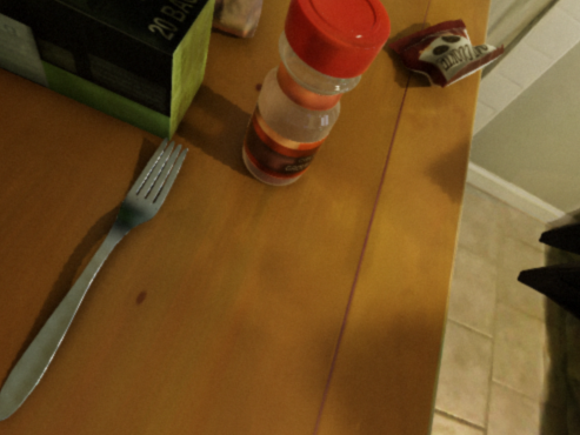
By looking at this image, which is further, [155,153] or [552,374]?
[552,374]

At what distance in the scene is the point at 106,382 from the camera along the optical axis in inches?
8.85

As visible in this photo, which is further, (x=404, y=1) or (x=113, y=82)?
(x=404, y=1)

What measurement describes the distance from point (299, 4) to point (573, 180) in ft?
5.613

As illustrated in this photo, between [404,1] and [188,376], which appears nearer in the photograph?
[188,376]

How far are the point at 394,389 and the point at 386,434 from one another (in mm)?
30

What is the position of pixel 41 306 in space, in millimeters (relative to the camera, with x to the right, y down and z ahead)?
(-139, 51, 234)

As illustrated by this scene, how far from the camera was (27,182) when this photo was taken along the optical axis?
0.866ft

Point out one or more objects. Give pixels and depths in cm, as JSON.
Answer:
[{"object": "fork", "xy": [24, 372], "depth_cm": 21.4}, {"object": "bottle", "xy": [299, 88], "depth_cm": 23.9}]

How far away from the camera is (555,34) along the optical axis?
1159mm

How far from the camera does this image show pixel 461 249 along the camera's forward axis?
151.7 cm

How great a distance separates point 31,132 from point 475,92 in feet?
1.376

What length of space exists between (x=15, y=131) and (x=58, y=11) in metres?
0.084

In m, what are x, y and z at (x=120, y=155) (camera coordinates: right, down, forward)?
(-0.114, -0.040, 0.292)

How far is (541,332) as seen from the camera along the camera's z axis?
57.42 inches

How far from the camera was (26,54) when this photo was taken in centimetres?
27.5

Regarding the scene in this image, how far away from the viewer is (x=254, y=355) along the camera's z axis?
25.5 centimetres

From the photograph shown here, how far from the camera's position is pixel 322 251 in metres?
0.306
